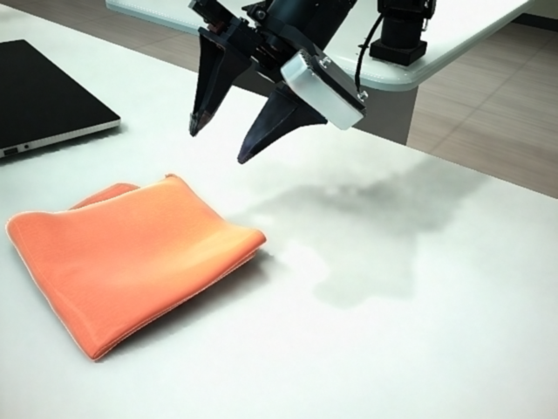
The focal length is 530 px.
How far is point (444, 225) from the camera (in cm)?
48.4
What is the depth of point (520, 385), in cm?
34.3
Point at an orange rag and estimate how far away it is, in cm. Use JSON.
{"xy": [111, 293], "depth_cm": 36.0}
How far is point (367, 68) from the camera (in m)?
0.809
